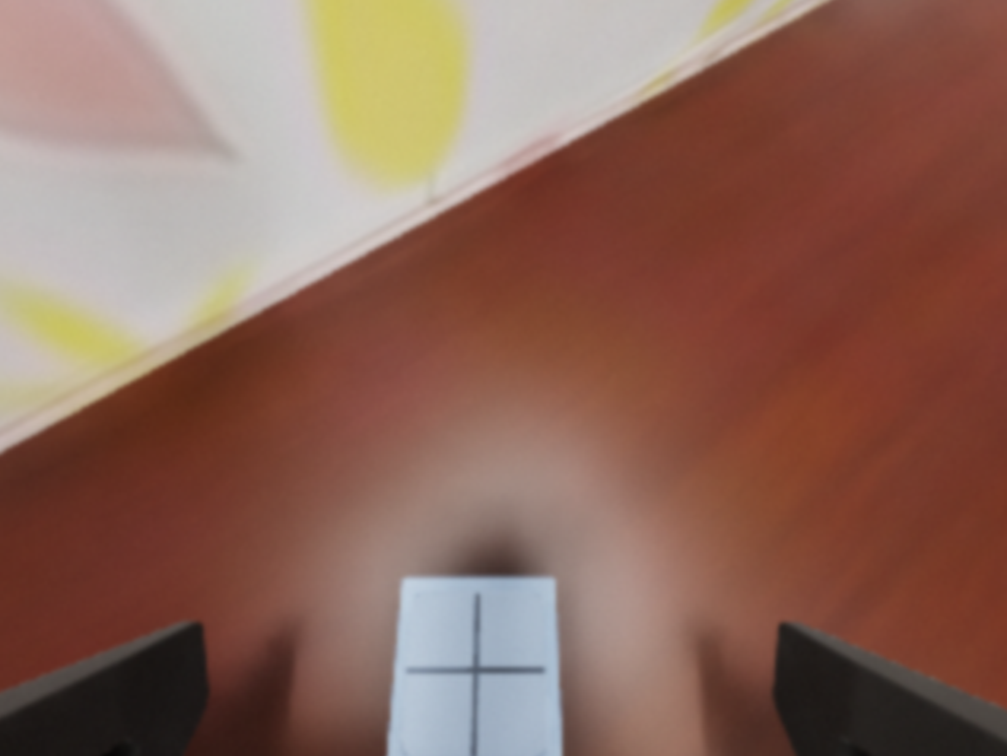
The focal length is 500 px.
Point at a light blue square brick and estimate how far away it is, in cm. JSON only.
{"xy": [478, 649], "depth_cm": 9.4}
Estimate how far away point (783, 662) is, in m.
0.075
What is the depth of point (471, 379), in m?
0.145
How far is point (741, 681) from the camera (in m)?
0.112
